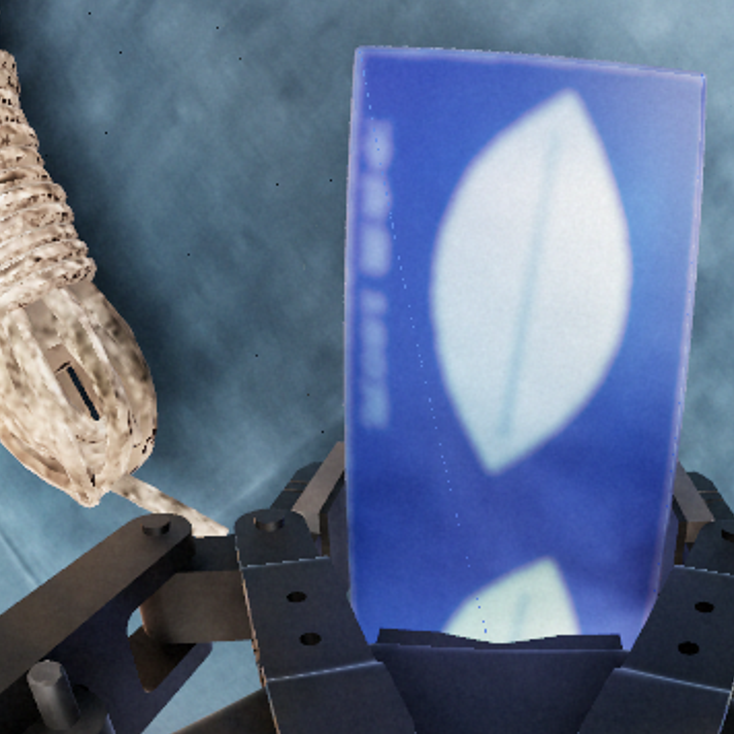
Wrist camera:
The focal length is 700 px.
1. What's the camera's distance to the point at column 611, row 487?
11.1 centimetres.
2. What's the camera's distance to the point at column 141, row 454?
16.2 centimetres.
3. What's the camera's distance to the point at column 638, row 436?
10.8 centimetres.
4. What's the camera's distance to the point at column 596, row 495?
11.2 centimetres.
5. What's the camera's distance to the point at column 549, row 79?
9.8 centimetres.
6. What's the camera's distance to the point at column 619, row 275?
10.3 centimetres.
